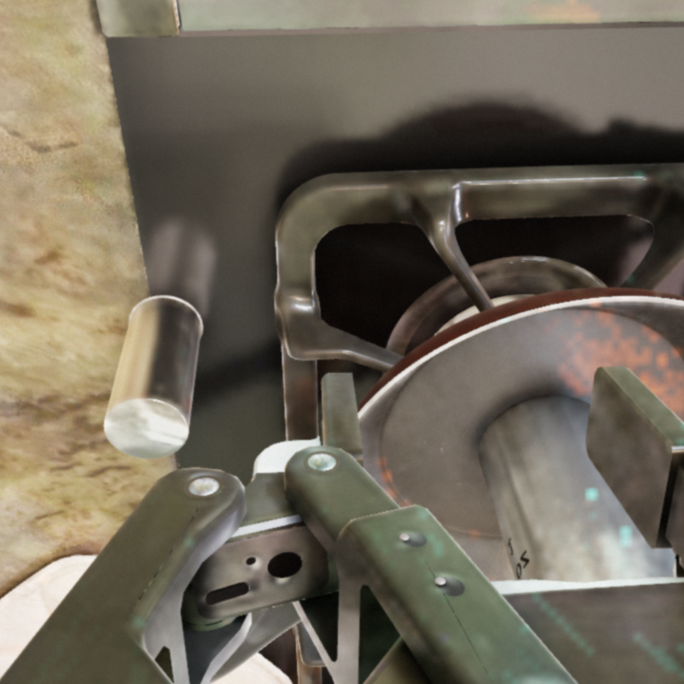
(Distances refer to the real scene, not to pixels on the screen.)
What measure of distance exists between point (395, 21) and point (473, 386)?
14.8cm

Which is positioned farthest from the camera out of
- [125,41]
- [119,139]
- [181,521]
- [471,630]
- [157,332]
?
[157,332]

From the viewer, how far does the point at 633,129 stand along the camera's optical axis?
0.323 m

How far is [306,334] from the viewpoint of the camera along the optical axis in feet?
1.048

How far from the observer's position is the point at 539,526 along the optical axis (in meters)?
0.282

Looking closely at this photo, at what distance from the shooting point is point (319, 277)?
355 mm

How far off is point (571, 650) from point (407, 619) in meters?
0.019

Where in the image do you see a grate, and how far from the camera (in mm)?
(675,189), 303 mm

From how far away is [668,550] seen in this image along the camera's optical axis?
0.270 metres

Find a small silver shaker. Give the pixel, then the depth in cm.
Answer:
(167, 351), 32.3 cm

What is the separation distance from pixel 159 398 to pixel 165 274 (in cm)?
7.3

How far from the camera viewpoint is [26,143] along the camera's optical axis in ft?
1.012

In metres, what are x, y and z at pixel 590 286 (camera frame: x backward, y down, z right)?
(-0.367, -0.027, 0.119)

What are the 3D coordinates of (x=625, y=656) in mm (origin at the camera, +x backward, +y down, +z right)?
(-85, 35, 32)

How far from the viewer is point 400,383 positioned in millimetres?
318

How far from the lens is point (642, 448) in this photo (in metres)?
0.143

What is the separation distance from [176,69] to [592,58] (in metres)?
0.163

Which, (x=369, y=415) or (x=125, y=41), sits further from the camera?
(x=369, y=415)

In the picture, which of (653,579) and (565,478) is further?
(565,478)
